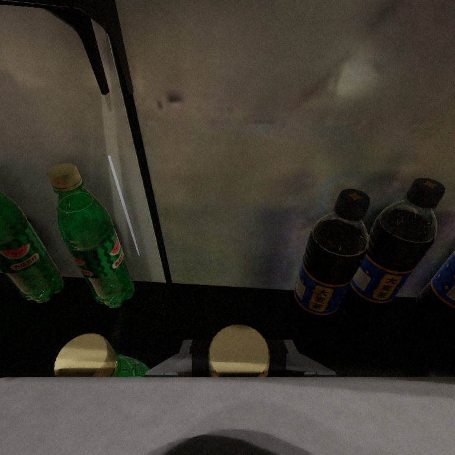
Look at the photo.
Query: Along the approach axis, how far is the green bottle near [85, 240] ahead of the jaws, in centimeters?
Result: About 18.7 cm.
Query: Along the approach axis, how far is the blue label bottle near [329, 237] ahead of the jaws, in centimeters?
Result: About 14.0 cm.
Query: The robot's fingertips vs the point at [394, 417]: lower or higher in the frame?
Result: Higher.
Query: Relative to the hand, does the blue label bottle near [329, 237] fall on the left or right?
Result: Right.
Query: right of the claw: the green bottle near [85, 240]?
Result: No.
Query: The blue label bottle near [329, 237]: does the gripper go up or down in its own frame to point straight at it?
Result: Up.
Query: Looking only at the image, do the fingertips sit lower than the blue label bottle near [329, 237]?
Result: Yes.
